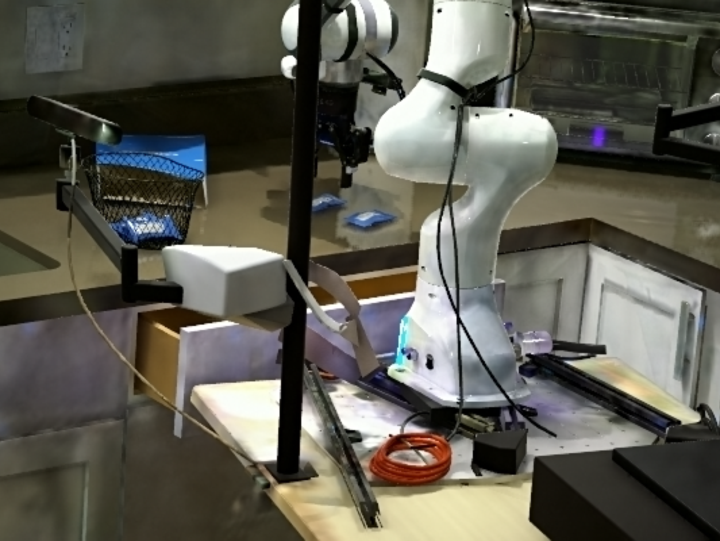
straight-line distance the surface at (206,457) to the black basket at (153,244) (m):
0.34
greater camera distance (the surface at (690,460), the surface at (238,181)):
surface at (238,181)
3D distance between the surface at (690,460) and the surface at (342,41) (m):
1.06
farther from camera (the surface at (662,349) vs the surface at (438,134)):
surface at (662,349)
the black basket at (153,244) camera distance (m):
4.20
